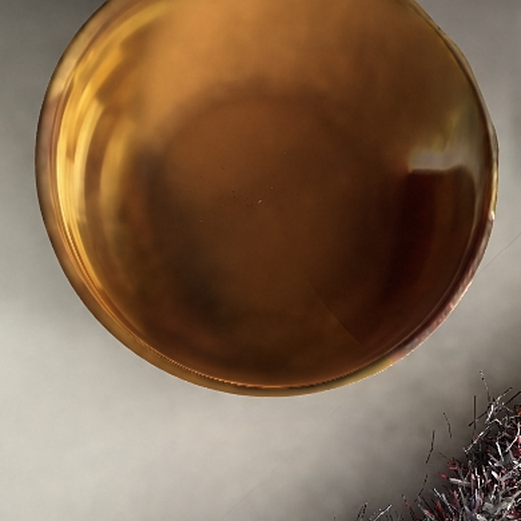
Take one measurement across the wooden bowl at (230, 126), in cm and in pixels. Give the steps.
Physical span ~ 29.4 cm
Edges: (37, 193), (498, 193)
Span in the image = 498 - 37 = 461 px
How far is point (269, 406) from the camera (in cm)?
125.6
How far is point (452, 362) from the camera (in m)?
1.250
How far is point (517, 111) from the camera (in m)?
1.268
